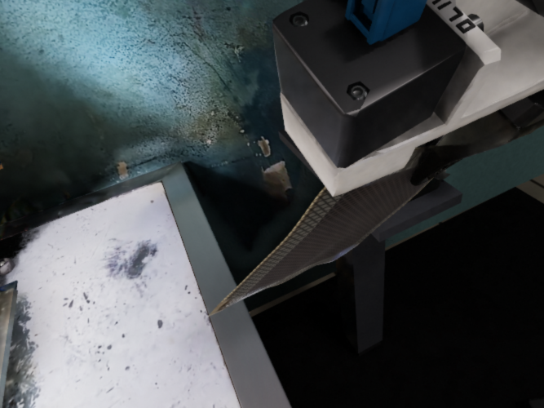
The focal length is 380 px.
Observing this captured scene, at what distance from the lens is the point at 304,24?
0.078 meters

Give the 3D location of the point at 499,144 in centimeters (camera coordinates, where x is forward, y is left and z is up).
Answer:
(13.0, -8.1, 2.1)

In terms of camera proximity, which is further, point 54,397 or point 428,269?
point 428,269

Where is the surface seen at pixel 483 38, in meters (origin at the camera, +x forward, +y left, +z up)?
(0.072, -0.042, 0.033)

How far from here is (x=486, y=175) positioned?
832 millimetres

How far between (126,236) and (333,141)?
0.380m

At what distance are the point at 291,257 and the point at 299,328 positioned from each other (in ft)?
1.860

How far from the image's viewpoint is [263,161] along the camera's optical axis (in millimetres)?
582

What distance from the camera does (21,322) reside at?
0.353 meters

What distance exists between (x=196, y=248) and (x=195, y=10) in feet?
0.882

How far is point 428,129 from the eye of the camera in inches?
3.67

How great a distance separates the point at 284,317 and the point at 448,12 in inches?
28.62

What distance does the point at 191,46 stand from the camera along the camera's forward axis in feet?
1.477

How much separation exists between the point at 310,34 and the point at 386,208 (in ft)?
0.595

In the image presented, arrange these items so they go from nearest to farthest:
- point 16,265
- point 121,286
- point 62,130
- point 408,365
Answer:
1. point 121,286
2. point 16,265
3. point 62,130
4. point 408,365

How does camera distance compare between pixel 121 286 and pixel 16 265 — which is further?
pixel 16 265

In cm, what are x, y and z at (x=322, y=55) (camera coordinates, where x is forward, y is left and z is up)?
(7.4, -1.0, 2.9)

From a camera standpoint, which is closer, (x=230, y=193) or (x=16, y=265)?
(x=16, y=265)

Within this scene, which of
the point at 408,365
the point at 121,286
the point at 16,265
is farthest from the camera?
the point at 408,365

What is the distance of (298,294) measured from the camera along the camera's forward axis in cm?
78.6

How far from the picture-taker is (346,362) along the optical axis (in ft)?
2.170

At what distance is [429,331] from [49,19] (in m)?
0.719

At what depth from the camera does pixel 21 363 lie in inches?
12.62
